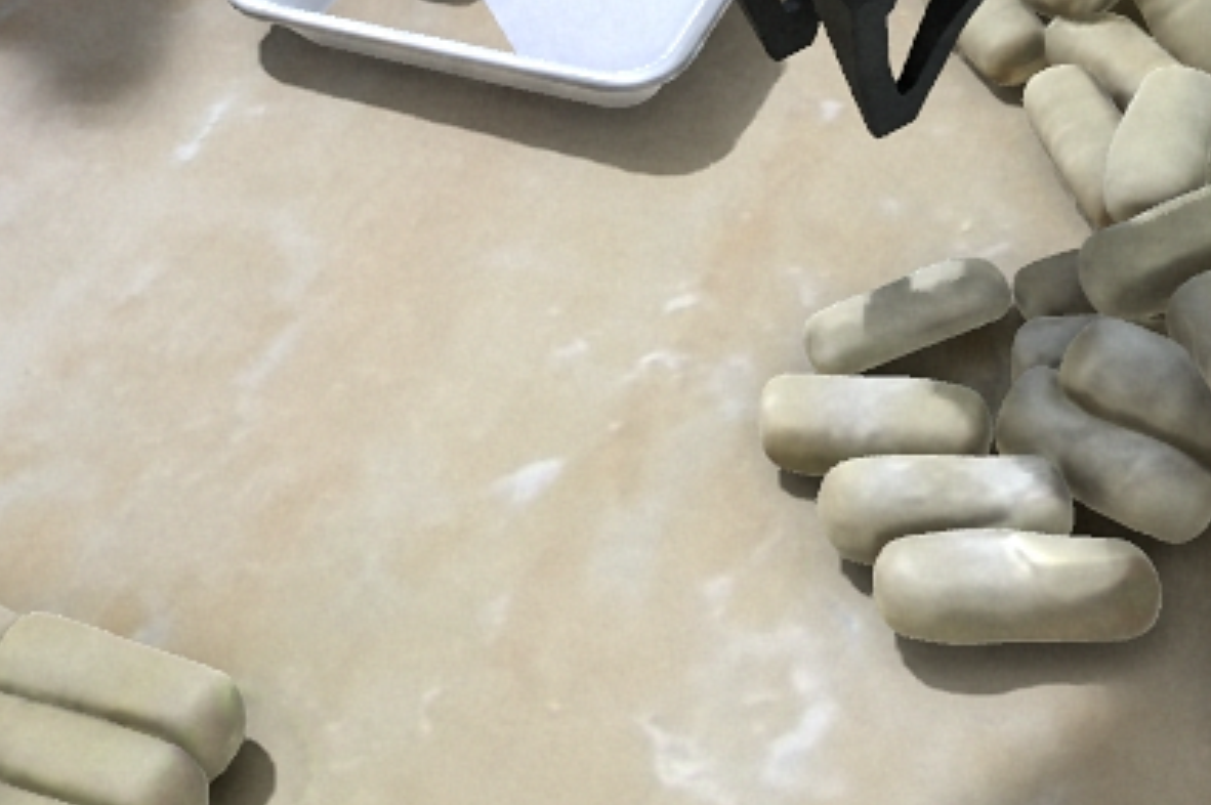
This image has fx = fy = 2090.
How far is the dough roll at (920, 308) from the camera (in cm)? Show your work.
True span ≈ 6.2 cm
Edge pixels: (805, 353), (1004, 276)
Apparent span = sqrt((1004 - 805)^2 + (353 - 276)^2) = 213 px
Distance from the camera = focal length * true span / apparent span = 2090 * 6.2 / 213 = 60.8 cm
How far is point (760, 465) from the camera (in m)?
0.586
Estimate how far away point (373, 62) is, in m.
0.717
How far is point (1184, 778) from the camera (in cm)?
51.1
